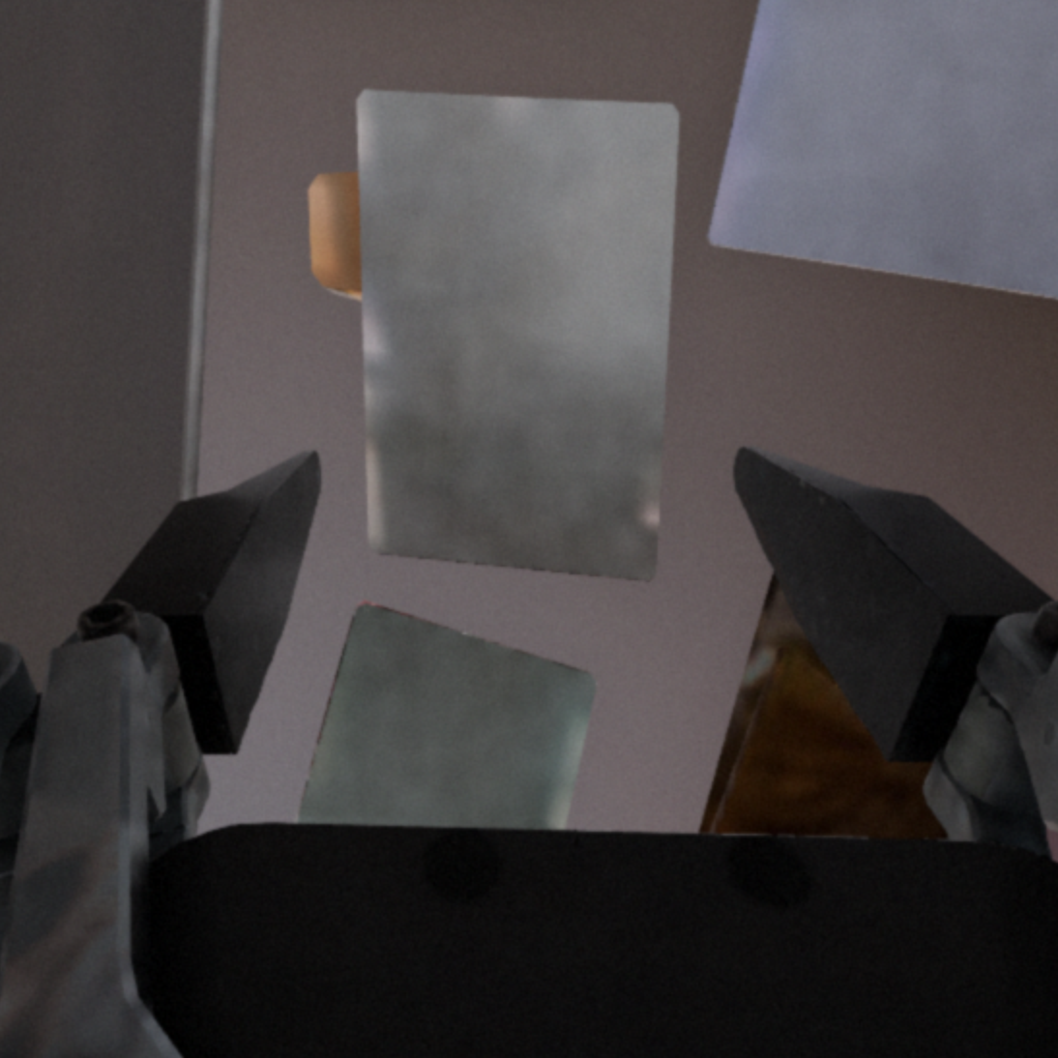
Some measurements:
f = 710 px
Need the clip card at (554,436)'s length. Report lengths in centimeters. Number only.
8.8
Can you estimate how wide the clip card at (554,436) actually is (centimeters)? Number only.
5.9
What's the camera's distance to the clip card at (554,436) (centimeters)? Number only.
14.3
